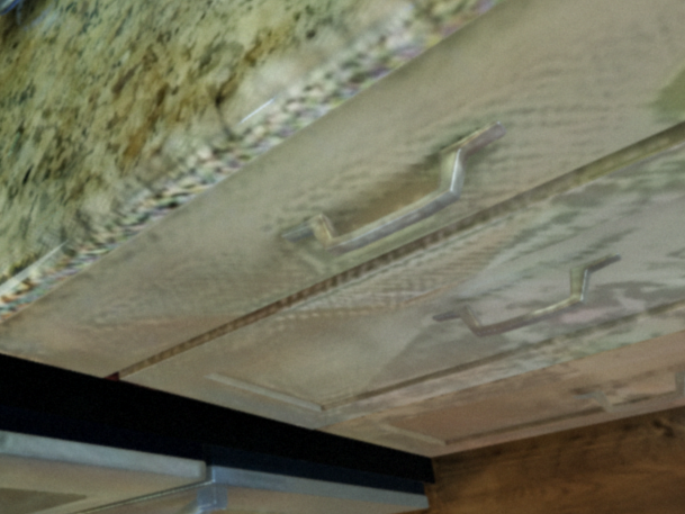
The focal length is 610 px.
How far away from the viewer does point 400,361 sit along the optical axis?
59.1 cm

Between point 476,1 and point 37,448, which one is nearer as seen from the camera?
point 476,1

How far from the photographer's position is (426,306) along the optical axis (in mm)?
486

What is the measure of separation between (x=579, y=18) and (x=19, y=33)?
41.6 centimetres

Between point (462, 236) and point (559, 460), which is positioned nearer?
point (462, 236)

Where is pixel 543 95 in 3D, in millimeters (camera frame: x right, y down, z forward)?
(86, -70, 282)

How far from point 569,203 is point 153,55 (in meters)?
0.241

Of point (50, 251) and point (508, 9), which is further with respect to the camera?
point (50, 251)

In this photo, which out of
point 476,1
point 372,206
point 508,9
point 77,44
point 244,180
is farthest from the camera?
point 77,44

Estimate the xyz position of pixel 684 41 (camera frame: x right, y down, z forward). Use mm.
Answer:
(134, -85, 267)

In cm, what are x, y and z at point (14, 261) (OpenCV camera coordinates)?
(-18.8, 0.2, 32.4)

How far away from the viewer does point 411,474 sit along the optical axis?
100.7 centimetres

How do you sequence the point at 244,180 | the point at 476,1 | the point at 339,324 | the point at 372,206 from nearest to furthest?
the point at 476,1
the point at 244,180
the point at 372,206
the point at 339,324

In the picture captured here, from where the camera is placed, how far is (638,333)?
0.568 m

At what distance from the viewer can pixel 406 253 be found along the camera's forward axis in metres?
0.400

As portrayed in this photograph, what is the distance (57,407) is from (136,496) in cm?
22.6

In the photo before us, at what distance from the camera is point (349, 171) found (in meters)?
0.310

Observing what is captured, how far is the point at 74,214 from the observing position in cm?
29.5

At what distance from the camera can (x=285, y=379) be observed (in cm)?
60.4

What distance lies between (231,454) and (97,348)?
0.948 ft

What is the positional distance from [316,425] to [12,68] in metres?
0.513

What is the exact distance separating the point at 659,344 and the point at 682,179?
0.290 meters

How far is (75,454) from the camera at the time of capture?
20.52 inches
